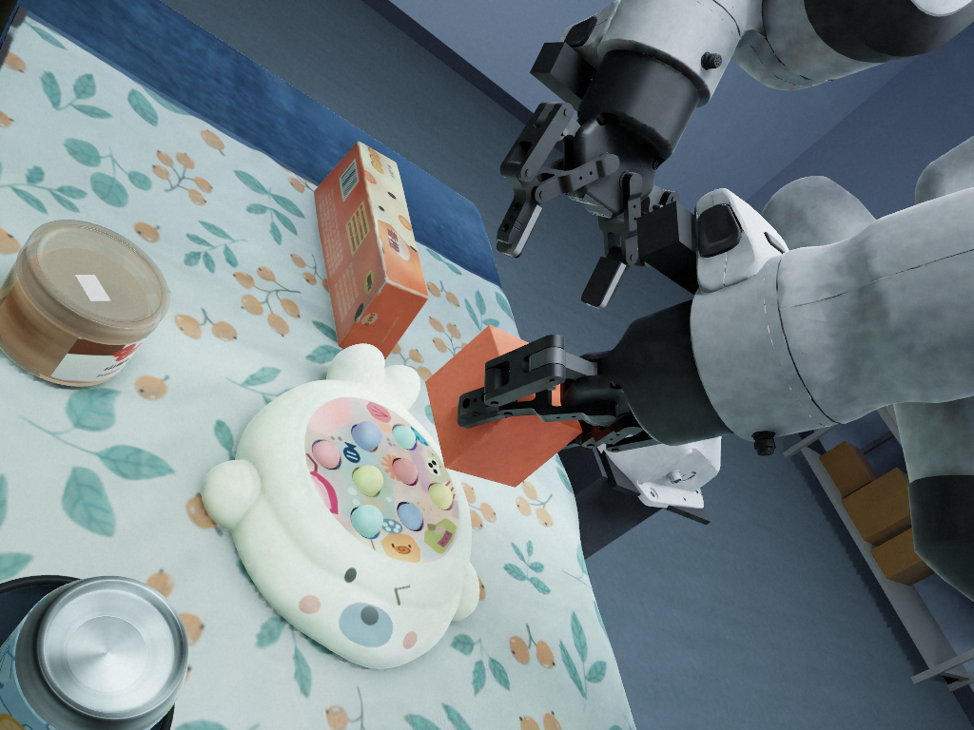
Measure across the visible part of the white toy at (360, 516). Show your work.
True span ≈ 20.1 cm
Edge pixels: (280, 395), (441, 636)
Span in pixels = √((441 − 280)² + (636 − 395)²) = 290 px
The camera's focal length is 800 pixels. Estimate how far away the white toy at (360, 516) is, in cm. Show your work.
Distance = focal length × true span ÷ span in pixels = 800 × 20.1 ÷ 290 = 55.4 cm
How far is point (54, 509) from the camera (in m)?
0.441
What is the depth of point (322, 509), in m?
0.513
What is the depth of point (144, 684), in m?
0.271
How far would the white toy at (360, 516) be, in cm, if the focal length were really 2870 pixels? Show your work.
Distance = focal length × true span ÷ span in pixels = 2870 × 20.1 ÷ 290 = 198.9 cm
